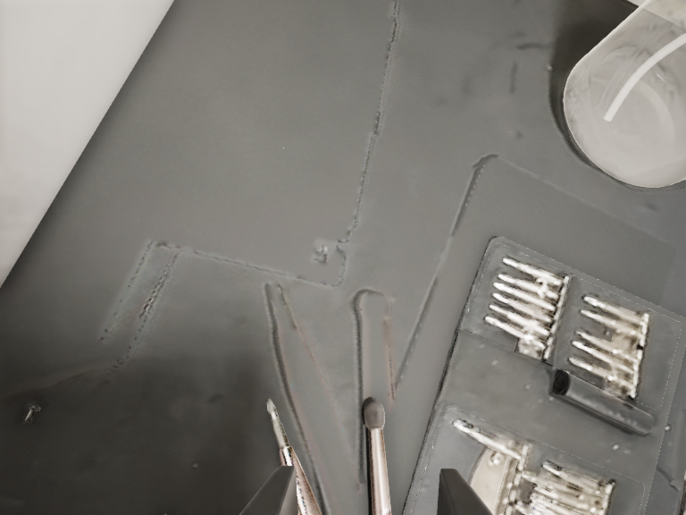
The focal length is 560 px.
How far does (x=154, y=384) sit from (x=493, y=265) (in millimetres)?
150

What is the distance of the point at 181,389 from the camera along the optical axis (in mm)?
210

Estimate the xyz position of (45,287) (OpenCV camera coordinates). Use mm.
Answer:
(-110, 11, 208)

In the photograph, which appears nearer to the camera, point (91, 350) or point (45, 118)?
point (45, 118)

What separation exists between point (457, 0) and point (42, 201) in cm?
22.1

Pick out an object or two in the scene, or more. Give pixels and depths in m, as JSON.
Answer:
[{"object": "brush", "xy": [377, 489], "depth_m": 0.211}]

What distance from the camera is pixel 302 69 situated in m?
0.259

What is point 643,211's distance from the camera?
0.936 feet

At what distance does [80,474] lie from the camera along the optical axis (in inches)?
7.69

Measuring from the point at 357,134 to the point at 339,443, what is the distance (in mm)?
134

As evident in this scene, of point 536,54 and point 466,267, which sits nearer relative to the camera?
point 466,267

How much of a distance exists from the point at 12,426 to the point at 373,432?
128mm

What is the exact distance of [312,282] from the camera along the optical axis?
9.19 inches

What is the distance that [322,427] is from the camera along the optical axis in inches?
8.63

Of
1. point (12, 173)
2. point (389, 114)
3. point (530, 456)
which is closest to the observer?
point (12, 173)

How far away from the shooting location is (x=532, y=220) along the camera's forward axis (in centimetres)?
26.8

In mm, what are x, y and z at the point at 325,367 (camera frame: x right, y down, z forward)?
(-7, 44, 226)

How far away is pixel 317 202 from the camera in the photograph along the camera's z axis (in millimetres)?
244
